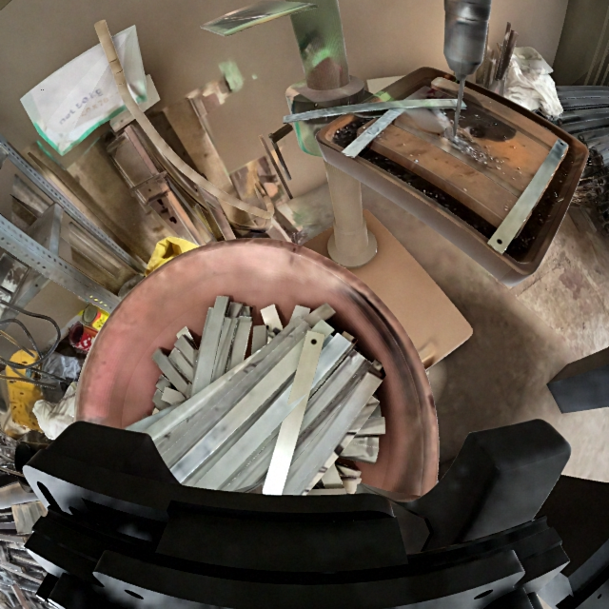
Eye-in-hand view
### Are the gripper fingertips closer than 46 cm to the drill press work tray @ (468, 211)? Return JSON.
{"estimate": true}

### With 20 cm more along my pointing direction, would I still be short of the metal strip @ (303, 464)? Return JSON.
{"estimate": false}

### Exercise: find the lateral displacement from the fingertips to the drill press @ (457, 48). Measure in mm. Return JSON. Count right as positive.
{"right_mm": 141}

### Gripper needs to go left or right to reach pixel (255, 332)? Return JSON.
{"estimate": "left"}

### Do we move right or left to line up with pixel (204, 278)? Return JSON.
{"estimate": "left"}

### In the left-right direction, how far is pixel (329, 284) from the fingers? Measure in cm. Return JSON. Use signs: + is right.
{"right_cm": 2.3}

